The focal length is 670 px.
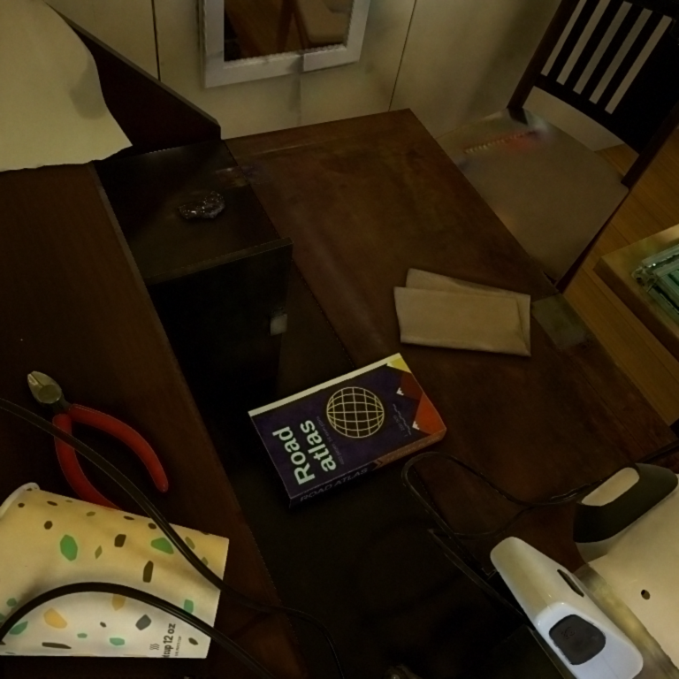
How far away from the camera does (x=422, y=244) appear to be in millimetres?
940

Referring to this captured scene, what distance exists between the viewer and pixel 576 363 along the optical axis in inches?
33.91

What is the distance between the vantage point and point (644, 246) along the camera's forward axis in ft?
3.56

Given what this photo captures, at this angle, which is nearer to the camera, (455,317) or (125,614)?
(125,614)

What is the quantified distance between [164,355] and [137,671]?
0.665ft

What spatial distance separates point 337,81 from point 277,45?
0.22 metres

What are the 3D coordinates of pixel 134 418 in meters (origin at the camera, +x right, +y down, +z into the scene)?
(-0.135, 0.052, 0.444)

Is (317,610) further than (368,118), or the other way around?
(368,118)

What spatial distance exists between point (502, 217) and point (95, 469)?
4.017 ft

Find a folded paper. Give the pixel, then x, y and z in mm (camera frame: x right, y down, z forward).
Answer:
(430, 318), at (116, -27, 857)

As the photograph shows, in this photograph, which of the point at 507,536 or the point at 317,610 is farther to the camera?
the point at 507,536

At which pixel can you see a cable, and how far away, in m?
(263, 606), 0.372 m

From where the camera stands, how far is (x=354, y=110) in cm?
172.5

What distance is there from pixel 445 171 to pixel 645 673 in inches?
31.90

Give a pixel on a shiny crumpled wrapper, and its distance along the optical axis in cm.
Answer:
(213, 208), 90.7 cm

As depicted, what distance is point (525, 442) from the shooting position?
778mm

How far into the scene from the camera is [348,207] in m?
0.96

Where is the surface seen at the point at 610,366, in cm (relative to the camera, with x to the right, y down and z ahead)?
(35.1, 3.5, 86.9)

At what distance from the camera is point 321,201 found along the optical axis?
0.96 meters

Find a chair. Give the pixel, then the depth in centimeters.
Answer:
[560,204], 153.0 centimeters

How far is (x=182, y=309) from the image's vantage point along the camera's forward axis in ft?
1.93
